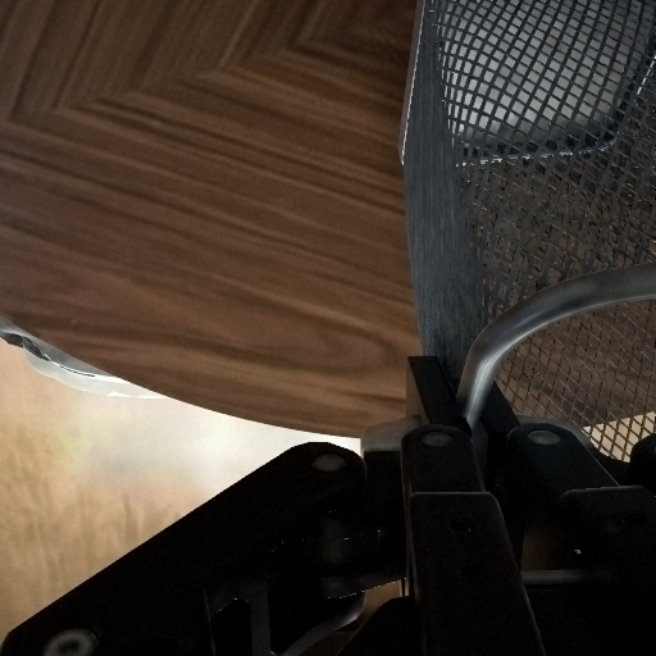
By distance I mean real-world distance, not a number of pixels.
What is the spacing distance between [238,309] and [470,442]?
167mm

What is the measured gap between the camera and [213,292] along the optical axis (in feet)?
0.902

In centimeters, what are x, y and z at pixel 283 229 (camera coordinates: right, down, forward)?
(-1.5, -3.4, 26.5)

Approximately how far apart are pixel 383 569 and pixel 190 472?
1.406 metres

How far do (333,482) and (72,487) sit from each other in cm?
148.0

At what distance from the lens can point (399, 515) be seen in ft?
0.390

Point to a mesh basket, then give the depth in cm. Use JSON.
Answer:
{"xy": [468, 74], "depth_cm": 14.9}

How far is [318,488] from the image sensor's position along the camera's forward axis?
112 mm

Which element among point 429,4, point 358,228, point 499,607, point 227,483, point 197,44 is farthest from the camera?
point 227,483

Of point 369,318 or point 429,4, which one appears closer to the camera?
point 429,4

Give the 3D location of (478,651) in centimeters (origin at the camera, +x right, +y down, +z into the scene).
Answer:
(1.5, 3.2, 7.5)

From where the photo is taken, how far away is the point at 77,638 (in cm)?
8.4

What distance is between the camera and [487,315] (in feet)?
0.410

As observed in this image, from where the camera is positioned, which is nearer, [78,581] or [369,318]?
[369,318]

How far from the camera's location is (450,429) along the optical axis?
12.7cm

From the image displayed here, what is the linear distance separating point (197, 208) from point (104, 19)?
6.4 cm

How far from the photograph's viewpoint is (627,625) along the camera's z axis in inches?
3.45

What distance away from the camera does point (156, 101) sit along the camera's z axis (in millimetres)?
243
